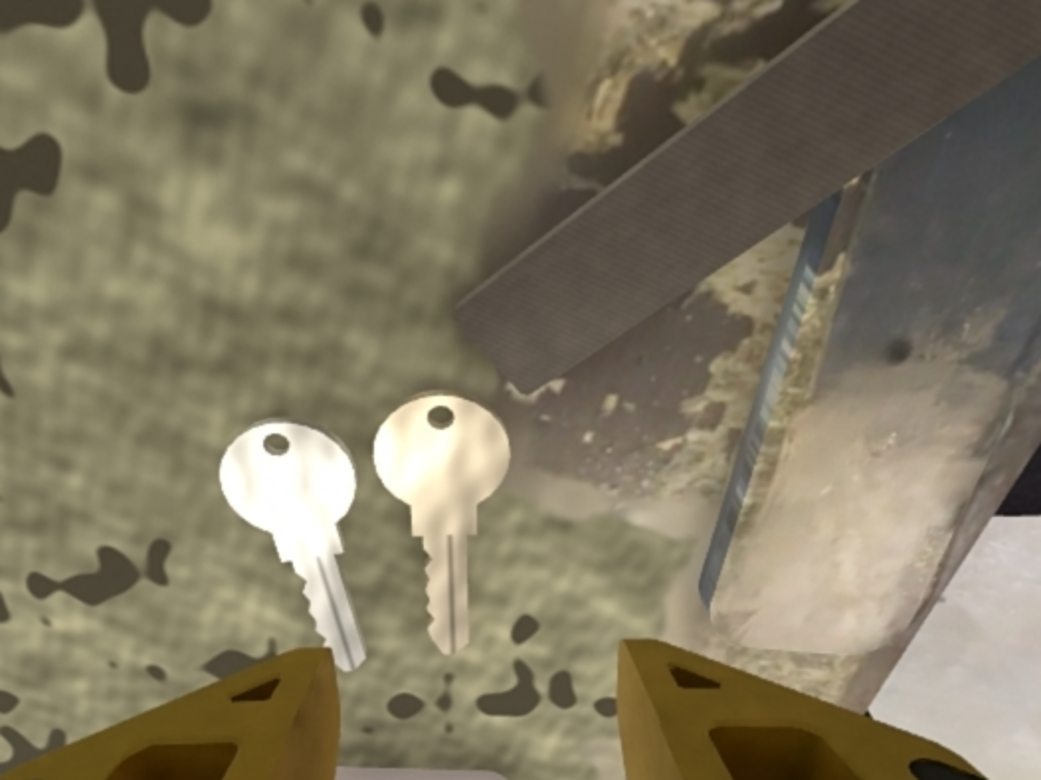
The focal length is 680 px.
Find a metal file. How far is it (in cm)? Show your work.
Position in the image: (937, 60)
Endpoints: (773, 59), (861, 174)
Size in pixels = √((861 - 773)² + (174 - 59)²) = 145 px
Physical size ≈ 2.1 cm
Distance = focal length · physical size / size in pixels = 680 · 2.1 / 145 = 9.8 cm
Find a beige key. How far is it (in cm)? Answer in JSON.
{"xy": [436, 480], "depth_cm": 12.6}
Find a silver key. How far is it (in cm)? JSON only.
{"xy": [297, 491], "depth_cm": 12.7}
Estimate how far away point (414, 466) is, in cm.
12.5
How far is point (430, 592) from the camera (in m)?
0.14
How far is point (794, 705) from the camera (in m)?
0.07
